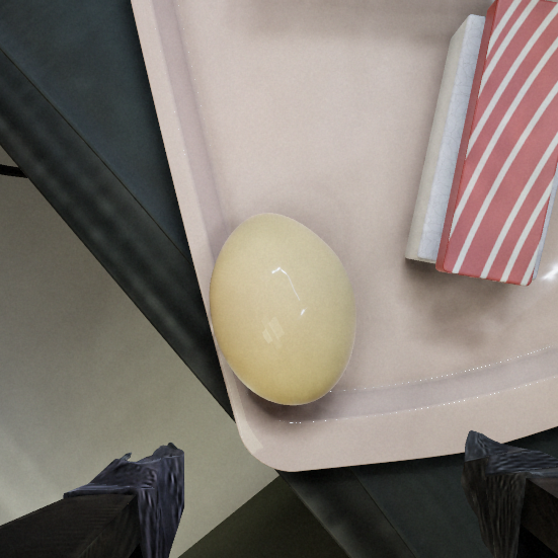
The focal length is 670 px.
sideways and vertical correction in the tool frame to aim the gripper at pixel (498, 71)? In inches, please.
right 2.0, up 2.8
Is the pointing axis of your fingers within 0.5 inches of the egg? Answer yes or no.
no
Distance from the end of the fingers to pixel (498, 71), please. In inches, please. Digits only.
4.5
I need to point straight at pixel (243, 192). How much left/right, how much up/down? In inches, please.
left 0.8, up 1.3
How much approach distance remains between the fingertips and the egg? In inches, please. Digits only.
1.9
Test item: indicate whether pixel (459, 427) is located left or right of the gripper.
right
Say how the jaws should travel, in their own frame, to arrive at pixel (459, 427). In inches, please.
right 1.9, down 1.4, forward 2.4
